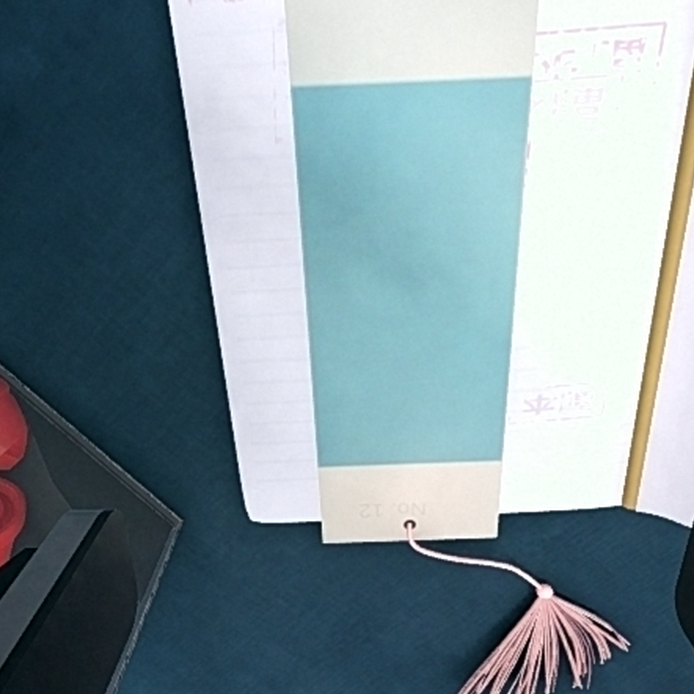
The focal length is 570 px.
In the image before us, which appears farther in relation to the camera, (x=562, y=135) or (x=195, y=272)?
(x=195, y=272)

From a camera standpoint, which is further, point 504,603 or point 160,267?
point 504,603

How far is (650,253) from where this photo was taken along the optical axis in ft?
0.58

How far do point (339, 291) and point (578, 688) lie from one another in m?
0.22

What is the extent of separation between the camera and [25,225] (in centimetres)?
17.7

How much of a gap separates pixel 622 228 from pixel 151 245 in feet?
0.47

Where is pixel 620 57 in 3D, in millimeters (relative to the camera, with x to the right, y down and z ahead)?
(74, -78, 154)

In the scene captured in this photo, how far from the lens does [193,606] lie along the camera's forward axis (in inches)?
9.35

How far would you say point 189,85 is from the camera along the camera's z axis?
0.512ft

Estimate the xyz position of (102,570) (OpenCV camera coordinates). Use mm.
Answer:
(-33, 31, 78)

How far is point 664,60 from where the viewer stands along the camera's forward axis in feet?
0.51

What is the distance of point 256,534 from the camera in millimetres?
223

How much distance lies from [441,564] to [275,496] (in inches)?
2.93

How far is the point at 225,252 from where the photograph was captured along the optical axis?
17.4 centimetres

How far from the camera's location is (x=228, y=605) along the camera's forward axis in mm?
237

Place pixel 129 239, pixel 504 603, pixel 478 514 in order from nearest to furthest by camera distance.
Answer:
pixel 129 239 < pixel 478 514 < pixel 504 603

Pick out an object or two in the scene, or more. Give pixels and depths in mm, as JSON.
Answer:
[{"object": "bookmark", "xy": [372, 138], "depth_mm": 161}]

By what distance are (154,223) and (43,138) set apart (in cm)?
3.8
